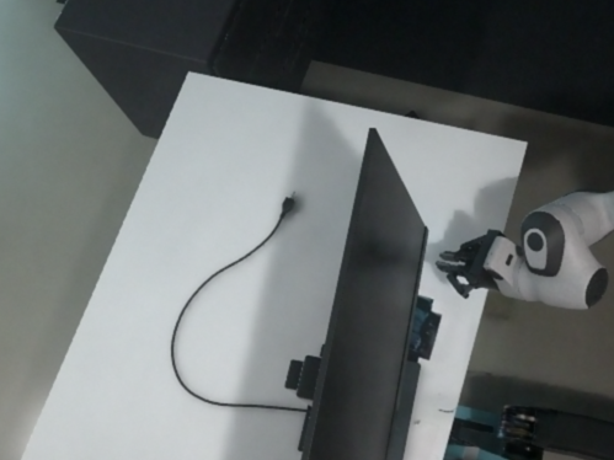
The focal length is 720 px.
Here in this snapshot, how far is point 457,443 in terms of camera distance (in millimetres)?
2065

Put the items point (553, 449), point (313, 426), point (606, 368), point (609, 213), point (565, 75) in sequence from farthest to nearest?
point (565, 75) → point (606, 368) → point (553, 449) → point (609, 213) → point (313, 426)

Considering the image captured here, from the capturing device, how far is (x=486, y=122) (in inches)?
97.70

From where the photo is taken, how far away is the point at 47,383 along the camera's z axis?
2.434m

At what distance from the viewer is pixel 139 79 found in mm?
2204

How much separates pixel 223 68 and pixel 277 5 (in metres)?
0.360

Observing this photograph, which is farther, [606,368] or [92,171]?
[92,171]

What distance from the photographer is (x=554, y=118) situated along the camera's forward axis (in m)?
2.441

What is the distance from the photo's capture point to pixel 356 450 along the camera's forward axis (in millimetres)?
1119

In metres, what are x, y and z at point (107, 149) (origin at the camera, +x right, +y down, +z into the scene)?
(-0.746, -0.301, 2.724)

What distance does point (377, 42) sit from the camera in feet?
8.763

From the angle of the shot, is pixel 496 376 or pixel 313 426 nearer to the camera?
pixel 313 426

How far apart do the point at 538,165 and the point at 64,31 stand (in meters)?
1.535

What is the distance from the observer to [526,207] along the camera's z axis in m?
2.347

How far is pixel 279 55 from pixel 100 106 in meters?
0.839

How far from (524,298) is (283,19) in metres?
1.384

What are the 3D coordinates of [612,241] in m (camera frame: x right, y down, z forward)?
(0.967, 0.037, 2.255)
